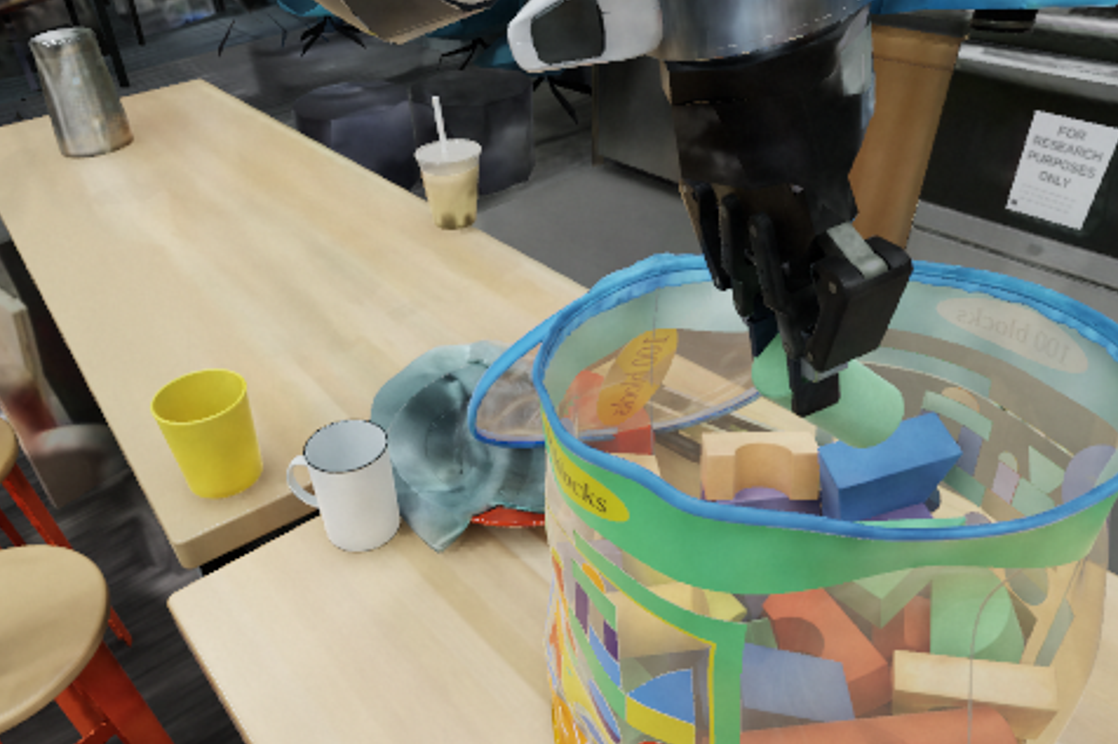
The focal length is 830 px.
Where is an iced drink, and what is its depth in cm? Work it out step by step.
Location: (452, 158)
Edges: (418, 161), (478, 165)
Span in the image = √((478 - 418)² + (165 - 161)²) = 60 px
Actual span ≈ 8.9 cm
Distance = focal length · actual span / span in the image = 830 · 8.9 / 60 = 123.1 cm
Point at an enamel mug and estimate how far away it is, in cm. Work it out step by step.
Location: (367, 498)
Edges: (331, 422), (351, 551)
Span in the image = √((351 - 331)² + (551 - 422)²) = 131 px
Actual span ≈ 11.6 cm
Distance = focal length · actual span / span in the image = 830 · 11.6 / 131 = 73.5 cm
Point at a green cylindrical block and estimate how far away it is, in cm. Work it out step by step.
Location: (865, 428)
Edges: (838, 441), (881, 378)
Span in the image = √((881 - 838)² + (441 - 378)²) = 76 px
Actual span ≈ 3.7 cm
Distance = focal length · actual span / span in the image = 830 · 3.7 / 76 = 40.4 cm
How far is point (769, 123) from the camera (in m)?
0.289
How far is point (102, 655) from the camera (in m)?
1.182
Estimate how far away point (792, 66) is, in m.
0.277
